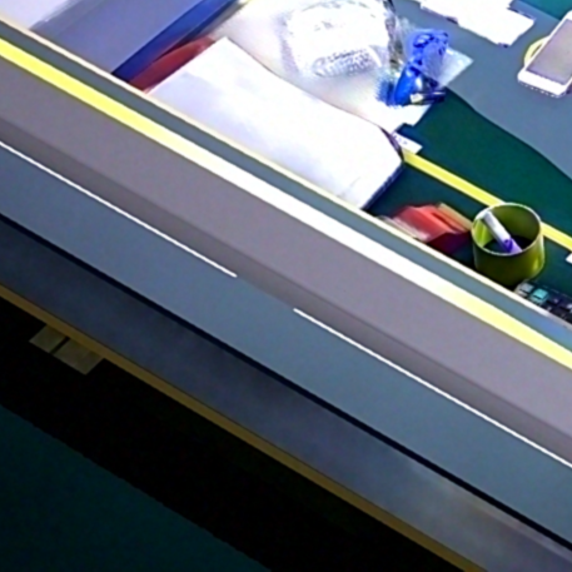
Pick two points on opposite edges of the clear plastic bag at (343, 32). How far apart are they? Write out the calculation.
Physical size ~ 12.4 cm
Edges: (300, 41), (395, 22)
Size in pixels = sqrt((395 - 300)**2 + (41 - 22)**2) = 97 px
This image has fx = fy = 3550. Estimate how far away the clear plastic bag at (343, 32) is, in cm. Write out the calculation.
Distance from the camera = focal length * physical size / size in pixels = 3550 * 12.4 / 97 = 453.8 cm
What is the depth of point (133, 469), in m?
4.080
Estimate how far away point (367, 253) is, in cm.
408.1
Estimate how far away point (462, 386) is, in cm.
249.1
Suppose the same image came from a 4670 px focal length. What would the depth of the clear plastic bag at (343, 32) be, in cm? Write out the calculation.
Distance from the camera = focal length * physical size / size in pixels = 4670 * 12.4 / 97 = 597.0 cm
